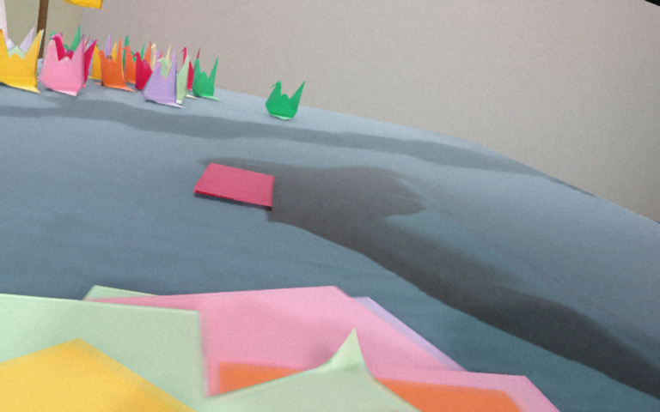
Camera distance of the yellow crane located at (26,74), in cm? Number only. 50.6
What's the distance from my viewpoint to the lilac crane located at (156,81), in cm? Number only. 58.3
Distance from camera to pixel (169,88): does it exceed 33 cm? Yep.
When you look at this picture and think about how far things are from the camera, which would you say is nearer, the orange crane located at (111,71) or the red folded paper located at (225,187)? red folded paper
